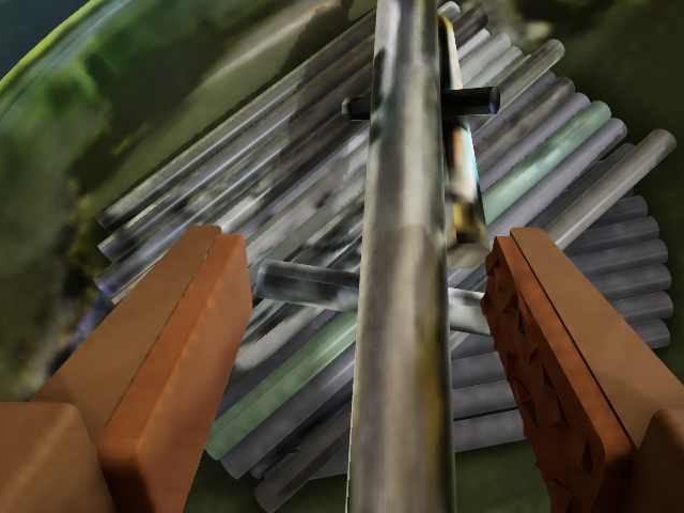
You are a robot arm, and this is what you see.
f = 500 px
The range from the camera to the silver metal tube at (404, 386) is 3 inches.
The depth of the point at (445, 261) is 3 inches.
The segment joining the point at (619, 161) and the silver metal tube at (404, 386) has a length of 4 inches.
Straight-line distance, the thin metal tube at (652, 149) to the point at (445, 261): 3 inches.
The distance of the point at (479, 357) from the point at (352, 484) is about 3 inches.
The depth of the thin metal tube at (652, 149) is 5 inches.
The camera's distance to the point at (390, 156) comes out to 4 inches.
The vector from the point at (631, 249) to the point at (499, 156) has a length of 2 inches.
